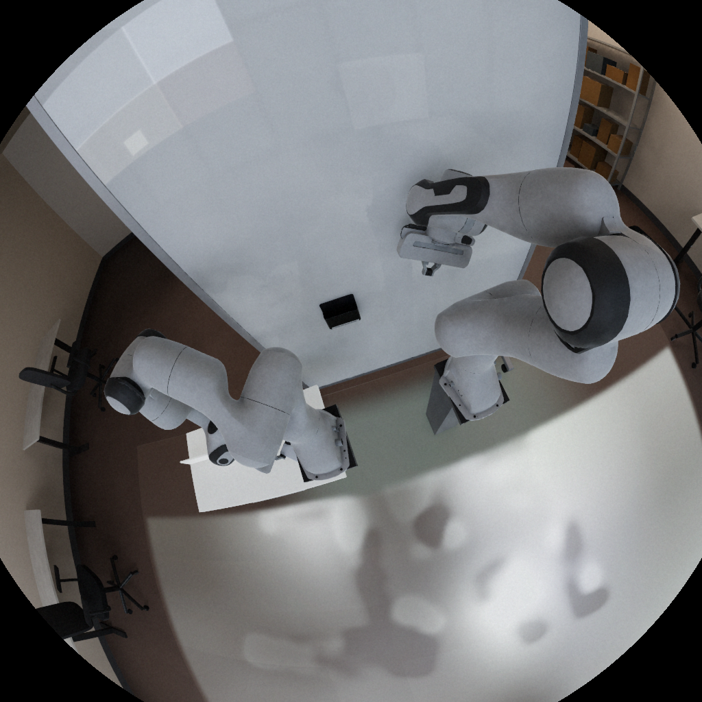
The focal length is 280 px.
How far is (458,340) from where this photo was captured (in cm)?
48.2

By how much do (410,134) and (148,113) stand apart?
55.1 cm

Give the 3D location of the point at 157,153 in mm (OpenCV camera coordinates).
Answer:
(-390, -396, 370)

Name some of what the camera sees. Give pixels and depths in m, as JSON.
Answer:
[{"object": "black marker holder", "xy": [332, 310], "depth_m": 1.013}]

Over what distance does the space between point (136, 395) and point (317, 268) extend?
0.60 meters

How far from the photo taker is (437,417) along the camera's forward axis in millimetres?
1242

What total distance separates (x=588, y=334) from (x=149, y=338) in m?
0.67

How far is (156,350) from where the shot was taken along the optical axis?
0.45 metres

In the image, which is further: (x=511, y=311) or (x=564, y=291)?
(x=511, y=311)

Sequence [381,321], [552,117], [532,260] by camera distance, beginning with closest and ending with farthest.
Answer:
[552,117] < [381,321] < [532,260]

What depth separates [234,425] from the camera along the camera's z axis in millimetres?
471

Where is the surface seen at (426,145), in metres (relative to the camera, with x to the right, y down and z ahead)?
(0.175, -0.479, 0.517)

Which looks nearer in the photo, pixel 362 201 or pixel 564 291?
pixel 564 291

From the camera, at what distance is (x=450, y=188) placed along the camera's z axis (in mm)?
378

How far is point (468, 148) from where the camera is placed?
53.1cm

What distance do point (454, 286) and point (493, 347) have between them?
2.297 ft

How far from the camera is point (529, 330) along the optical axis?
1.092 feet

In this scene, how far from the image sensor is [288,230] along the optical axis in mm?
663
